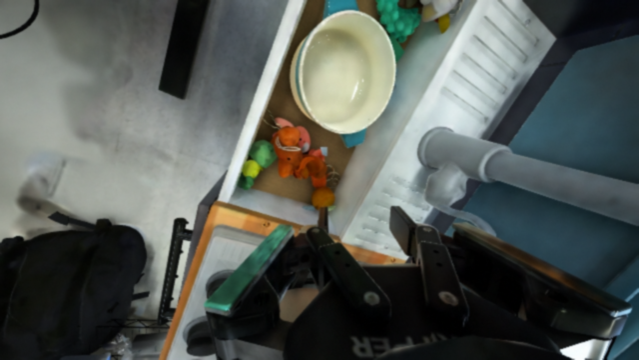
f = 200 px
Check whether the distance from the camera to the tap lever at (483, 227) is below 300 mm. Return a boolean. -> true
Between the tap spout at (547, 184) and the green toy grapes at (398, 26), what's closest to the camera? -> tap spout
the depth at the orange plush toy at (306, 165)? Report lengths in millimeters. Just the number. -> 248
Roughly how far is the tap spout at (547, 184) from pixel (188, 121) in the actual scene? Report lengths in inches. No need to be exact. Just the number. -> 33
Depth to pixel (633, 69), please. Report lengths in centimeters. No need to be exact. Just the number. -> 14
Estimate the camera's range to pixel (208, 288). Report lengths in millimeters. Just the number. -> 227
